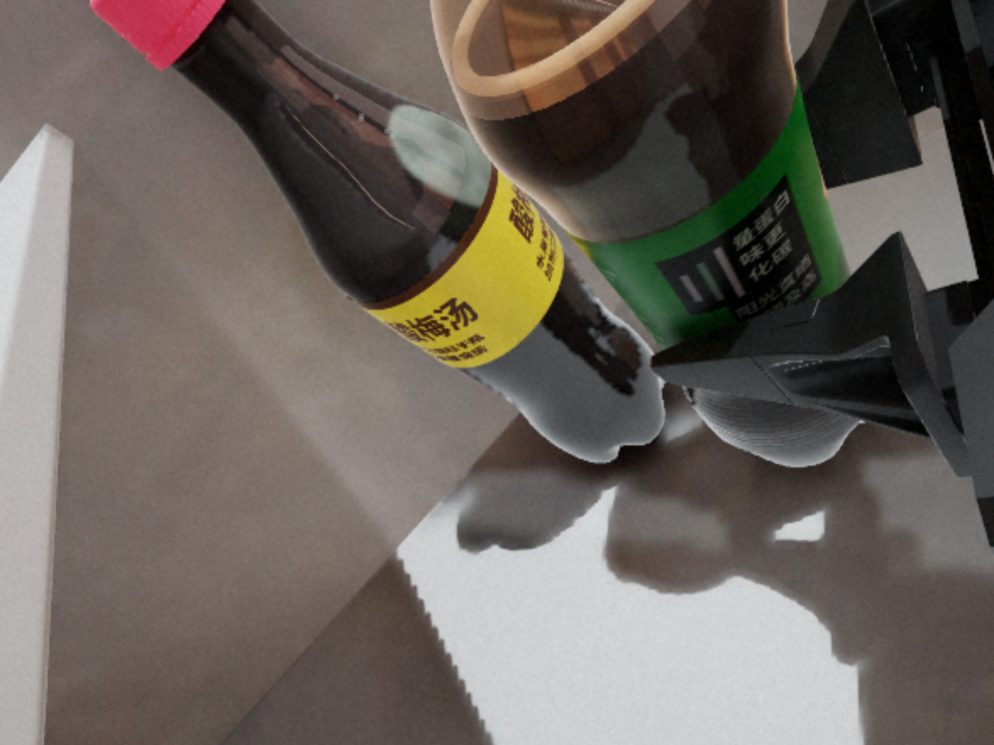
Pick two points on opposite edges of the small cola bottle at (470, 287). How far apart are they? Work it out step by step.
True size ≈ 20.0 cm
Opposite edges: (223, 1), (616, 455)
Size in pixels = √((616 − 223)² + (455 − 1)²) = 600 px
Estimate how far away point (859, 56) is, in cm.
15.9
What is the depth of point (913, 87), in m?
0.168
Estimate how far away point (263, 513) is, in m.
0.305
